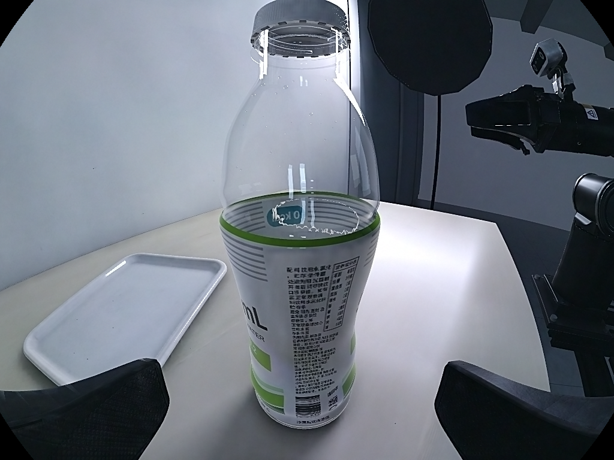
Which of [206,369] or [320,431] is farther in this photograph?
[206,369]

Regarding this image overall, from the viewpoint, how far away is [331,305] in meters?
0.092

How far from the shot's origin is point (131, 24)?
295 millimetres

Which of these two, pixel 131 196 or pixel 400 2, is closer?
pixel 131 196

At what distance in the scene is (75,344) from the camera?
0.154 m

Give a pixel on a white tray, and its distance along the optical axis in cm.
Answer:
[152, 302], 24.4 cm

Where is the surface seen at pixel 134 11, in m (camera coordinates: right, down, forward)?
(-0.372, -0.472, 0.283)

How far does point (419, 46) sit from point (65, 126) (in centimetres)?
157.7

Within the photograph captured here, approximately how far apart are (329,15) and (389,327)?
24.7cm

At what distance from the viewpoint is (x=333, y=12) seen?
0.064m

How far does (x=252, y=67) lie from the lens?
2.016 ft

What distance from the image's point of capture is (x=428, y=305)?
9.89 inches

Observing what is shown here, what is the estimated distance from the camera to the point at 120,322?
202 mm

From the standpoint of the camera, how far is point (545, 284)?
21.6cm

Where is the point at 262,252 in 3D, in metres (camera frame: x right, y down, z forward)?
(-0.014, 0.007, 0.078)

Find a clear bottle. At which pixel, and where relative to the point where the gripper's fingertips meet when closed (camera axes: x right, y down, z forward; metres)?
[316,153], offset (0.005, -0.077, 0.003)

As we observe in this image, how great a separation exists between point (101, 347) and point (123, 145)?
16.00 inches

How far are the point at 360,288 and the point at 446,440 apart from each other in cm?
13.8

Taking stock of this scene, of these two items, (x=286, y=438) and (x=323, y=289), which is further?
(x=286, y=438)
